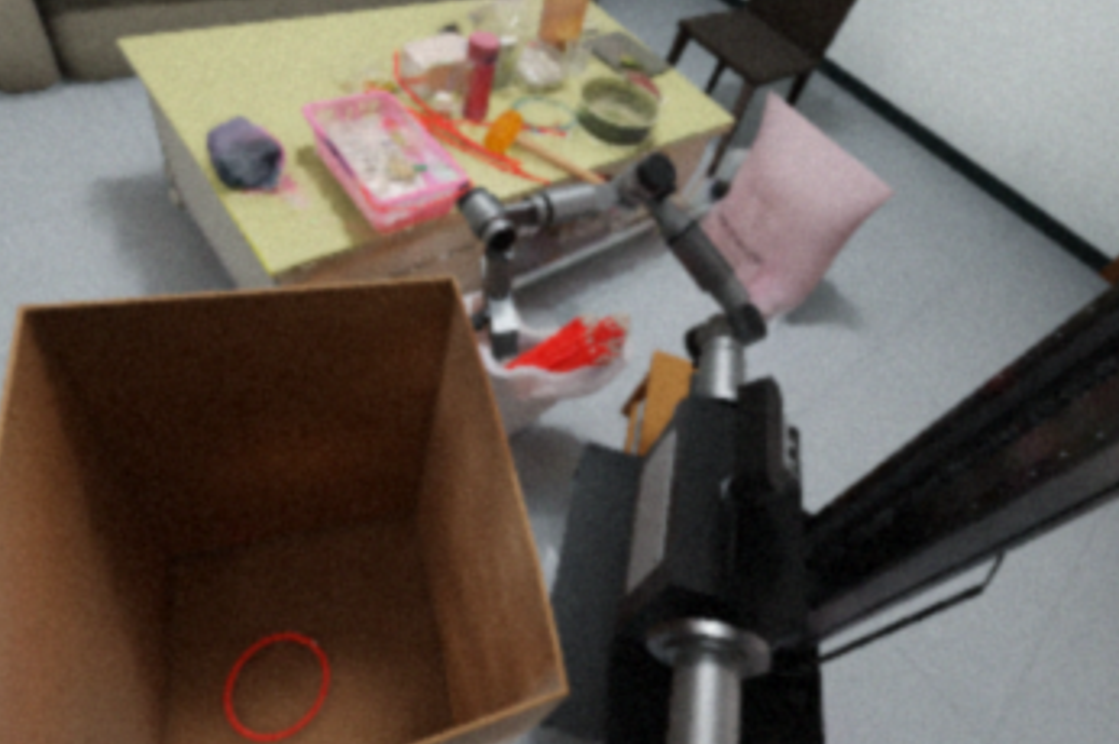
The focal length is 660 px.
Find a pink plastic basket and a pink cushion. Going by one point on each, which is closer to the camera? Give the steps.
Pink plastic basket: pixel (383, 211), depth ≈ 126.4 cm
Pink cushion: pixel (771, 257), depth ≈ 207.2 cm
Comparison: 126.4 < 207.2
Answer: pink plastic basket
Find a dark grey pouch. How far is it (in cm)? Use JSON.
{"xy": [237, 163], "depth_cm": 128.2}
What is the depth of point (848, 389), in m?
2.082
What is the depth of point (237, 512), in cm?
122.6
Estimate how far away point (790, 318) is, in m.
2.225
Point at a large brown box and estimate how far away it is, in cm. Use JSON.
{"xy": [114, 671], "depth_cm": 88.3}
